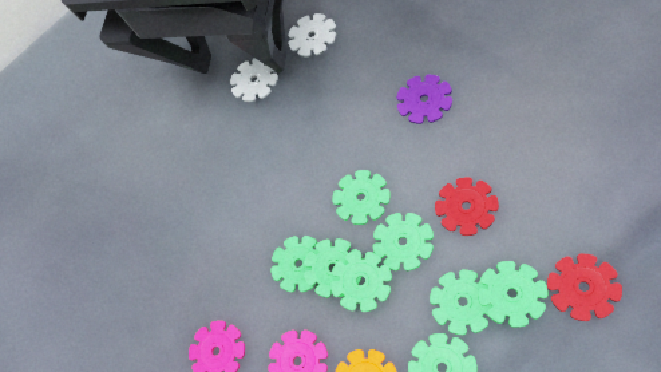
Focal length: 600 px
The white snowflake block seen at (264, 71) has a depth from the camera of 38.7 cm.
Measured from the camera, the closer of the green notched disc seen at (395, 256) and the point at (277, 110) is the green notched disc seen at (395, 256).
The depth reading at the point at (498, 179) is 31.9 cm.
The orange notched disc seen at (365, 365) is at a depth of 29.6 cm.
